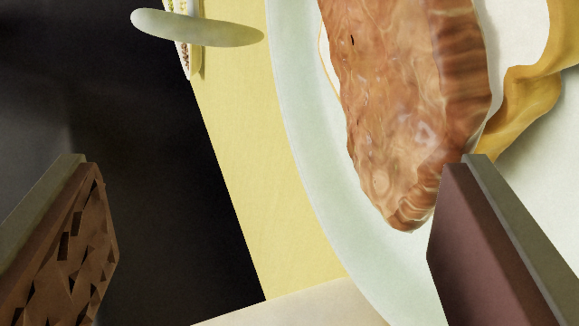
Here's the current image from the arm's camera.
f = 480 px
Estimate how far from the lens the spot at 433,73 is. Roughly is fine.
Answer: Approximately 12 centimeters.
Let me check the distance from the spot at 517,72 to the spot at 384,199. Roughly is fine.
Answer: Approximately 6 centimeters.
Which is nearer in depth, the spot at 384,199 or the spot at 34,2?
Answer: The spot at 384,199.
